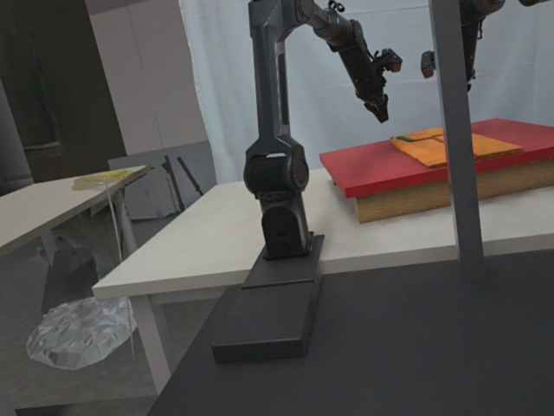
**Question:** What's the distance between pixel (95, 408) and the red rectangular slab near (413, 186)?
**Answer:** 1519mm

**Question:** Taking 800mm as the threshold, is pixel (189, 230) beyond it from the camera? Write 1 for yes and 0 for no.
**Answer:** 1

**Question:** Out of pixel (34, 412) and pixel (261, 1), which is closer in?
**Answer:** Pixel (261, 1)

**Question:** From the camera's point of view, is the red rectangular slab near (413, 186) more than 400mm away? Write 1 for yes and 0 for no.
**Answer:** 1

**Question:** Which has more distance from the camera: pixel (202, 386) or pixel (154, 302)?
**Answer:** Pixel (154, 302)

